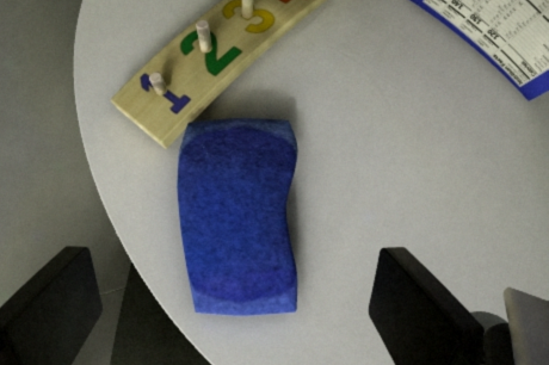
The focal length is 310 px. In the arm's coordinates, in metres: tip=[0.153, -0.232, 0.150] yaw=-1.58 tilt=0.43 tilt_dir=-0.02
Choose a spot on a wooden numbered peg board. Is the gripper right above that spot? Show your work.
Wooden numbered peg board: at (236, 43)
Where the gripper would land: (237, 259)
Gap right in the image ≈ -0.001 m
Gap up in the image ≈ 0.135 m
Image right, in the arm's axes = (cos(yaw), sin(yaw)) = (cos(-1.58), sin(-1.58)) = (-0.009, -1.000)
Image up, in the arm's axes = (-sin(yaw), cos(yaw)) = (1.000, -0.009)
Move = gap right × image right + gap up × image up = -0.001 × (-0.009, -1.000) + 0.135 × (1.000, -0.009) = (0.135, 0.000) m
New position = tip + move = (0.153, -0.232) + (0.135, 0.000) = (0.288, -0.232) m
Distance to move = √(0.135² + 0.000²) = 0.135 m
Lined up (within 0.02 m)? 0.135 ≥ 0.02, so no
